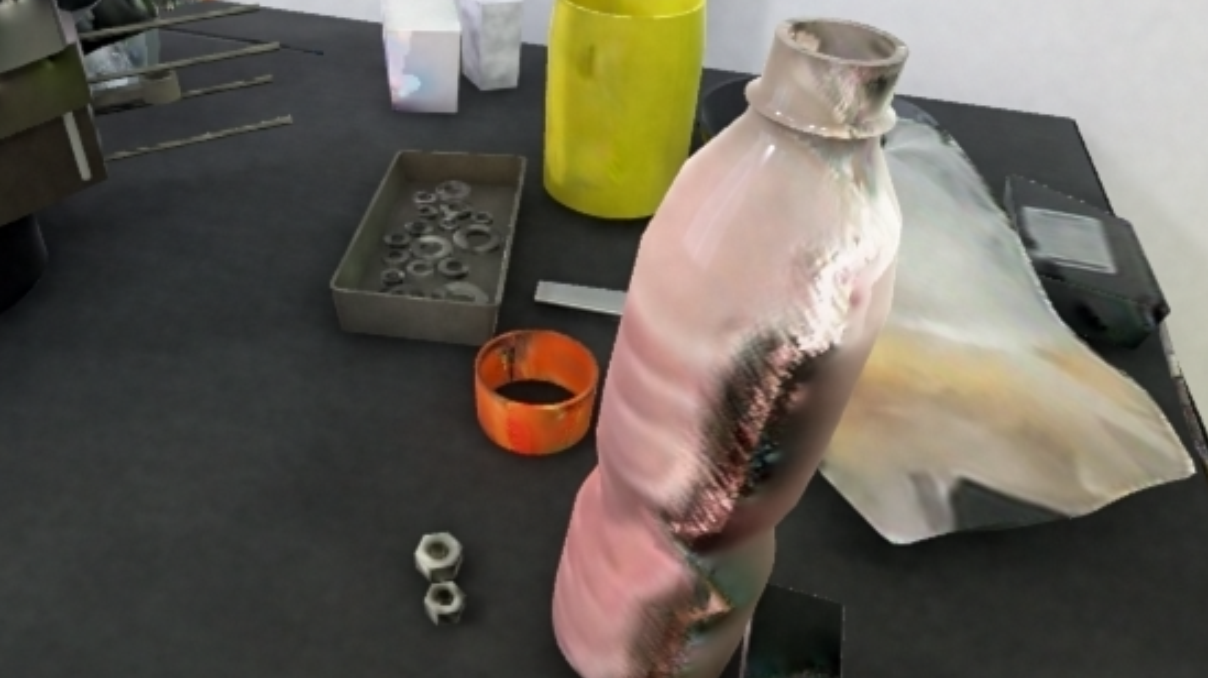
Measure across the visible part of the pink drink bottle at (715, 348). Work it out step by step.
Physical size ~ 5.6 cm
Edges: (625, 308), (844, 407)
Apparent size = sqrt((844 - 625)**2 + (407 - 308)**2) = 240 px
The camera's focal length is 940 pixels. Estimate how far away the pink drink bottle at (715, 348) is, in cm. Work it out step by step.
Depth = focal length * physical size / apparent size = 940 * 5.6 / 240 = 21.9 cm
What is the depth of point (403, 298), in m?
0.42
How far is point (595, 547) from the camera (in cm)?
26.8
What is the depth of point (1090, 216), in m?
0.49
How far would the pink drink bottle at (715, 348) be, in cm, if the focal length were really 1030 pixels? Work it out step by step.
Depth = focal length * physical size / apparent size = 1030 * 5.6 / 240 = 24.0 cm
